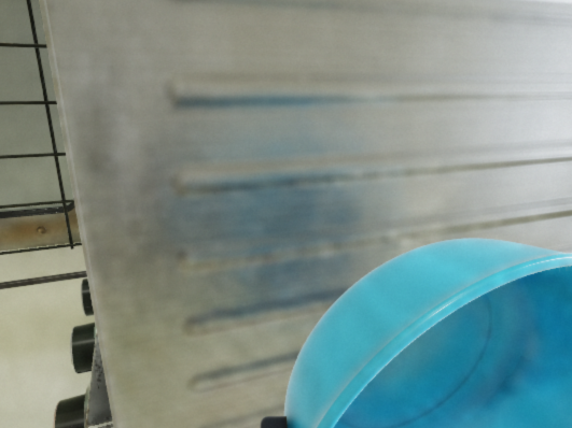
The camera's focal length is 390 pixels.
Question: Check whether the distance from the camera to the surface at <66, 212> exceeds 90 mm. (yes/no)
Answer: yes

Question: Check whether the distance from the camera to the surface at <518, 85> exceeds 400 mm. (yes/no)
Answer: no

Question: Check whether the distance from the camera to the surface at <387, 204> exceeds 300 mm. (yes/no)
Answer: no

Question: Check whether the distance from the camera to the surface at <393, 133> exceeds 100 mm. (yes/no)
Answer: yes

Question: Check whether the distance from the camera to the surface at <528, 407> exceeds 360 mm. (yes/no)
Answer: no

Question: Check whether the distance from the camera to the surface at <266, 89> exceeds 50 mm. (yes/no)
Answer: yes

